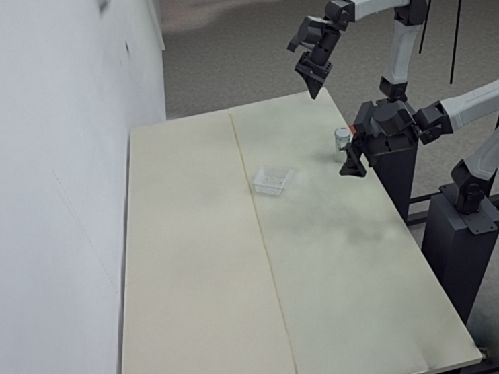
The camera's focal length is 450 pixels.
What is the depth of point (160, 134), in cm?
179.2
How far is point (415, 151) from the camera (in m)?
1.674
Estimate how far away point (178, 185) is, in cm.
154.9
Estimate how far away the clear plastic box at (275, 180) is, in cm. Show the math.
True size ≈ 11.6 cm
Edges: (255, 177), (289, 182)
Size in the image = sqrt((289 - 255)^2 + (182 - 177)^2) = 34 px
Distance = focal length * true size / size in the image = 450 * 11.6 / 34 = 153.5 cm
